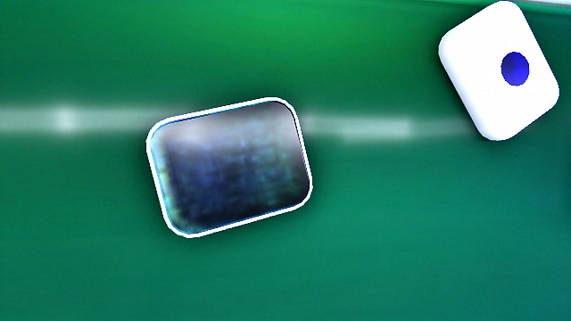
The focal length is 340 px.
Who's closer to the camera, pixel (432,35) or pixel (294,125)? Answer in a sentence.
Pixel (294,125) is nearer the lens.
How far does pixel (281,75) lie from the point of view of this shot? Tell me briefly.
Close to 121 mm.
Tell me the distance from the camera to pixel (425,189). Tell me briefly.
Estimated at 133 mm.
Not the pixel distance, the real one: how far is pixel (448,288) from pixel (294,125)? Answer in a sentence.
It's about 90 mm.
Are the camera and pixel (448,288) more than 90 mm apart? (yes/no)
yes
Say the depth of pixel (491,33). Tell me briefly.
Approximately 126 mm.
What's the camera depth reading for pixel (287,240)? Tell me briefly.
Looks like 121 mm.
